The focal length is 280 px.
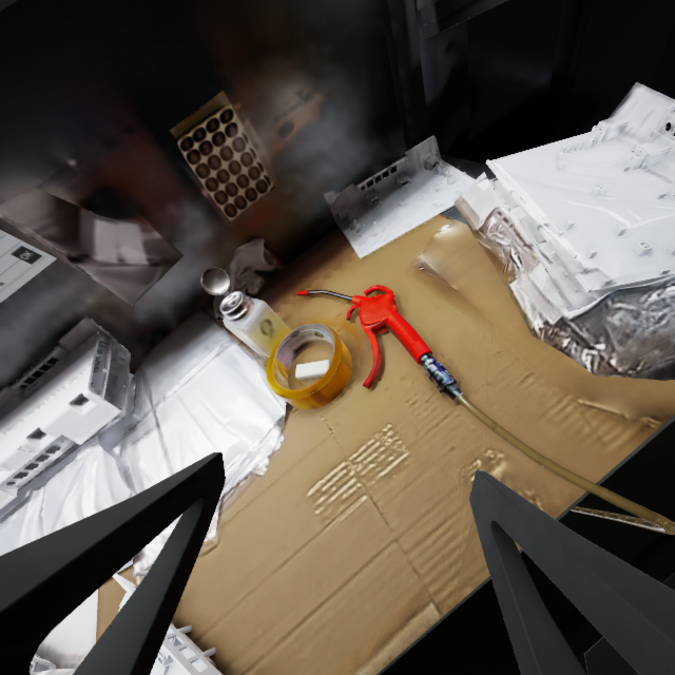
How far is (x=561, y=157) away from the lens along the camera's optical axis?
0.323m

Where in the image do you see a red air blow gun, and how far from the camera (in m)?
[387,313], 0.355 m

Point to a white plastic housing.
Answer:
(592, 180)

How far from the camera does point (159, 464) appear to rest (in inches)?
14.40

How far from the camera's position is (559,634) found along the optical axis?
7.0 centimetres

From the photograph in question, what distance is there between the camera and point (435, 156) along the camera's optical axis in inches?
20.25

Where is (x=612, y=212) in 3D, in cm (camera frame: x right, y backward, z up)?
(26.1, -26.8, 11.9)

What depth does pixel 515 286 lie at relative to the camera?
0.986 feet

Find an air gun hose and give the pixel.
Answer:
(655, 518)

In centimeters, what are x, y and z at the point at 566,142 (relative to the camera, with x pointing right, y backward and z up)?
(27.7, -33.9, 23.5)

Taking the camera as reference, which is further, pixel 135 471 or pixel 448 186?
pixel 448 186

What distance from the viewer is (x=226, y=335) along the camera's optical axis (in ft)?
1.491

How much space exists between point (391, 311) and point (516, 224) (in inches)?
6.67

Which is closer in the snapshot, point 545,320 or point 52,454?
point 545,320

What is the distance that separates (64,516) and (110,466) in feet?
0.206

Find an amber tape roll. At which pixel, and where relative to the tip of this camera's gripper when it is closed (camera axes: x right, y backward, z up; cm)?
(277, 369), offset (-8.2, -27.1, 0.7)

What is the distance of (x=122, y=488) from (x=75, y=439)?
0.287 ft

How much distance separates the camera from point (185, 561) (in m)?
0.083

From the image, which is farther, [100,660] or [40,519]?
[40,519]

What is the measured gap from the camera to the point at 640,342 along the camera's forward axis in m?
0.221

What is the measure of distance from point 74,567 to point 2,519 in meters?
0.533
